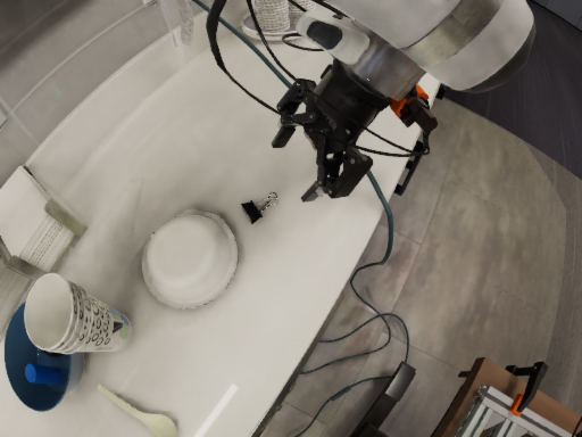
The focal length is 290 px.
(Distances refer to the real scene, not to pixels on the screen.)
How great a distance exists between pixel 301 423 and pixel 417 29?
1.263m

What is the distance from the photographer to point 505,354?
1.027 m

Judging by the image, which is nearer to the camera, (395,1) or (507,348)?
(395,1)

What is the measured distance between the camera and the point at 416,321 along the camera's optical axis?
3.775 feet

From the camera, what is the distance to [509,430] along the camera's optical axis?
0.328 meters

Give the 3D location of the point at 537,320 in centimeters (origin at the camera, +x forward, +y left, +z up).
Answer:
(107.5, -127.0, -52.5)

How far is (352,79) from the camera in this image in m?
0.251

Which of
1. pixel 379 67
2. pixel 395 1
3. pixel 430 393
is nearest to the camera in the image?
pixel 395 1

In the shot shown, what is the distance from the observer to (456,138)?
1.619 meters

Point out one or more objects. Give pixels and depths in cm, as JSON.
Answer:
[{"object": "napkins", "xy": [53, 255], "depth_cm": 39.6}, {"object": "paper cups", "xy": [104, 336], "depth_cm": 29.1}, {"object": "small black binder clip", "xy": [251, 208], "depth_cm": 44.0}]

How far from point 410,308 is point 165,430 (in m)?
1.128

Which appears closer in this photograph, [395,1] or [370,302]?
[395,1]

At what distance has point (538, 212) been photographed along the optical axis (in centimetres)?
135.3

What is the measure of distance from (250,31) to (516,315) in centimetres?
163.3

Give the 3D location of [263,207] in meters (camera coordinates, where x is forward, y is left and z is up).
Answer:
(0.439, 0.042, 0.016)

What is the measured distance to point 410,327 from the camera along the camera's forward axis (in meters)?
1.141

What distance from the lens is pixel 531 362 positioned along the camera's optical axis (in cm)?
98.3

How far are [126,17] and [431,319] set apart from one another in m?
1.479
